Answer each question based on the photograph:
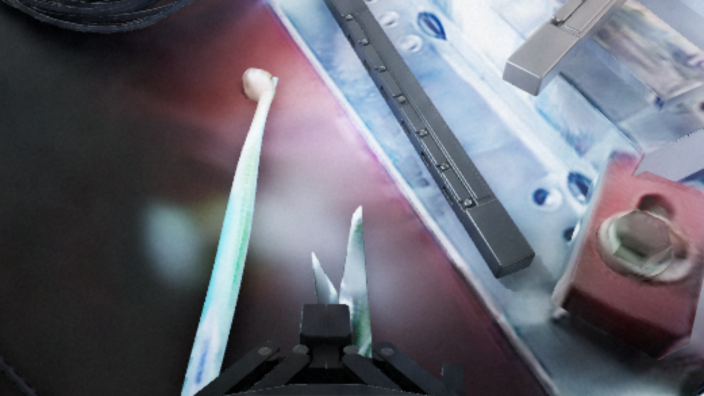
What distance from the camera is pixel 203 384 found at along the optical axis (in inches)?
9.55

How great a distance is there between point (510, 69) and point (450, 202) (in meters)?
0.069

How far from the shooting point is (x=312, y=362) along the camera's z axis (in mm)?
177

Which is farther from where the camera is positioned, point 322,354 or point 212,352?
point 212,352

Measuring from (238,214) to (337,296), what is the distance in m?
0.058

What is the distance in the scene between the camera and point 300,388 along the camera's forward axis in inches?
6.13

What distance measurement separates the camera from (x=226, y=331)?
0.844ft

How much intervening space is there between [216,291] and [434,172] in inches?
4.76

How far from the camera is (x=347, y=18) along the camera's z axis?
371 mm

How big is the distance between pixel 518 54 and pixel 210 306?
0.169m

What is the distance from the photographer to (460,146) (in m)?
0.318

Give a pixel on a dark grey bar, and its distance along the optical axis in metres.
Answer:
[457, 165], 0.310 metres

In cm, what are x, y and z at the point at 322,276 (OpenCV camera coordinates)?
(-1.3, 3.4, 27.8)

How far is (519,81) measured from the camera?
279 mm

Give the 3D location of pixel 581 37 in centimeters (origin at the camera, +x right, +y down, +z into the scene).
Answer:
(10.1, -7.1, 28.4)

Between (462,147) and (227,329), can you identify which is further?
(462,147)

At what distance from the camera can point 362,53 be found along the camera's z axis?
14.13 inches

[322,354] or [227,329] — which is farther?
[227,329]
